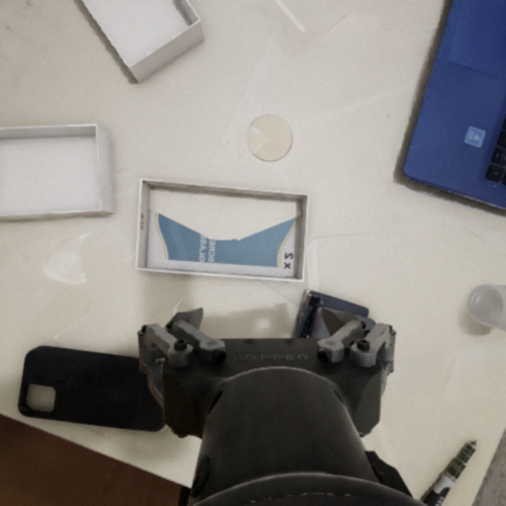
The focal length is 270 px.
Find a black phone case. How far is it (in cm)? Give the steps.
Pixel: (106, 383)
Opposite edges: (91, 424), (100, 352)
Size in the image = sqrt((100 - 91)^2 + (424 - 352)^2) = 73 px
Real size ≈ 7.4 cm
Depth = focal length * real size / size in the image = 270 * 7.4 / 73 = 27.4 cm
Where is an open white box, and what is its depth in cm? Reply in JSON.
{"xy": [69, 180], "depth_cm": 29.0}
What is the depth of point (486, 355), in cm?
31.4
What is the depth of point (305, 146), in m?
0.301
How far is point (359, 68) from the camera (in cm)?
30.1
